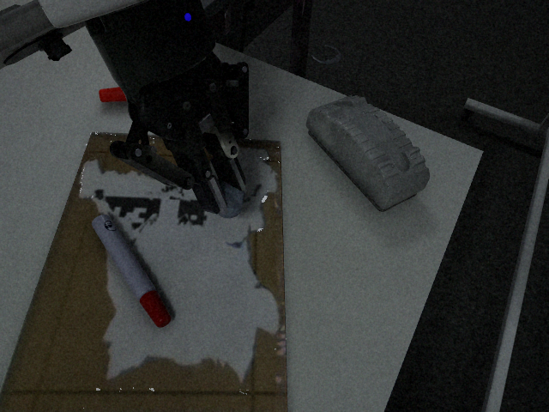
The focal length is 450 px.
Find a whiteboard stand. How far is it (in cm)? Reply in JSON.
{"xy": [493, 401], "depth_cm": 86.5}
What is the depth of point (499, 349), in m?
0.932
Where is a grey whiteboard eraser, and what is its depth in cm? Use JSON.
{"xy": [343, 137], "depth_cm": 45.9}
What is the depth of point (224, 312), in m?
0.377
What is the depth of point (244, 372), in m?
0.348
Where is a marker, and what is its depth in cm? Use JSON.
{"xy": [107, 231], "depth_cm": 39.8}
